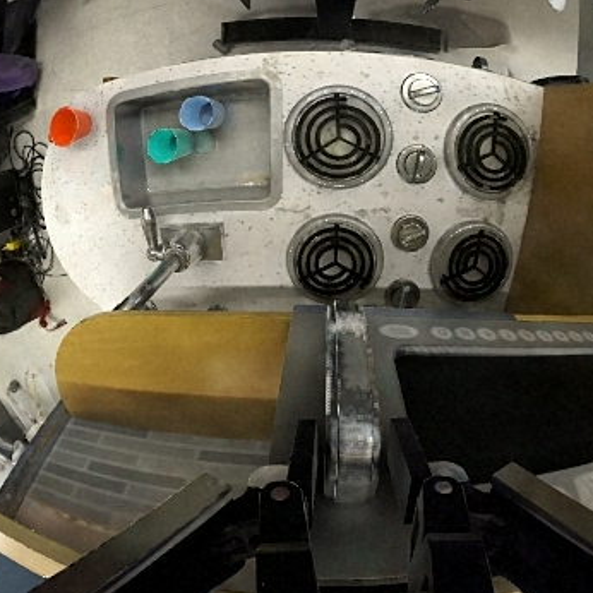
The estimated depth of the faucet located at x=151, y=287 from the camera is 33 cm.
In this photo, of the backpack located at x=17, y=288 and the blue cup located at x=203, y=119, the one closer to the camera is the blue cup.
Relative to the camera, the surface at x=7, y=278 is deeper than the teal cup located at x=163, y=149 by 55 cm.
